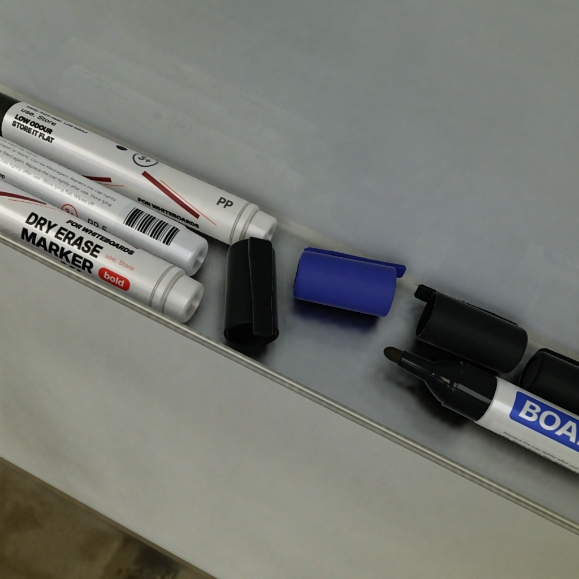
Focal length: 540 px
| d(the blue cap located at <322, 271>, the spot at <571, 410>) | 8.4 cm |
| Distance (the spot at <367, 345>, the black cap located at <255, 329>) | 4.2 cm |
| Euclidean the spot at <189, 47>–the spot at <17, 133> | 7.0 cm |
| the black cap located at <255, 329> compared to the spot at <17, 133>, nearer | The black cap located at <255, 329> |
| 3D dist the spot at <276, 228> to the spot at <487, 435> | 9.7 cm |
